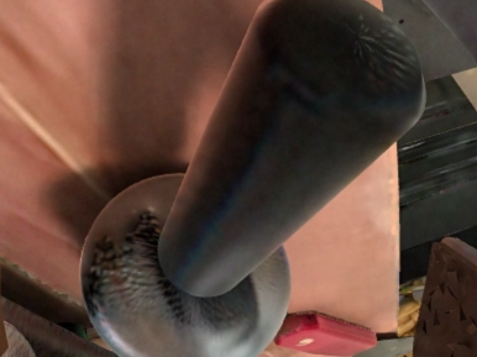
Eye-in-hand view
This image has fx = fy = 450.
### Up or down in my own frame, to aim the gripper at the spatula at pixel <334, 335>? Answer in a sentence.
In gripper coordinates, pointing straight at the spatula at pixel <334, 335> requires the gripper to move down.

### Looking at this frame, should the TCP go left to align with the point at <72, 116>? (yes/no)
yes

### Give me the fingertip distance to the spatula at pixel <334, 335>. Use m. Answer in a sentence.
The gap from the gripper tips to the spatula at pixel <334, 335> is around 0.214 metres.

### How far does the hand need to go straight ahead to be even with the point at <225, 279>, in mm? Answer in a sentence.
Ignoring sideways offset, the point at <225, 279> is ahead of the fingertips along the gripper's axis by 17 millimetres.

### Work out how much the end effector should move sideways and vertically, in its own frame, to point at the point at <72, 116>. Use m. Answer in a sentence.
The in-plane displacement from the gripper axis to the point at <72, 116> amounts to 0.040 metres left and 0.034 metres up.

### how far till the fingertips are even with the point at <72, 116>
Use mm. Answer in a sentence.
The along-axis distance from the fingertips to the point at <72, 116> works out to 48 millimetres.

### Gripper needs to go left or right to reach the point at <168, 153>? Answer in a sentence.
Relative to the gripper, the point at <168, 153> is on the left.

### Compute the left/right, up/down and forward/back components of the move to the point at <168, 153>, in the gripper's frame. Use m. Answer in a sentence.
The hand-frame displacement from the fingertips to the point at <168, 153> is 0.015 metres left, 0.021 metres up and 0.064 metres forward.

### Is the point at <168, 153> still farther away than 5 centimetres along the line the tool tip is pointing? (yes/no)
yes

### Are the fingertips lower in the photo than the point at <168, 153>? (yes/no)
Yes.

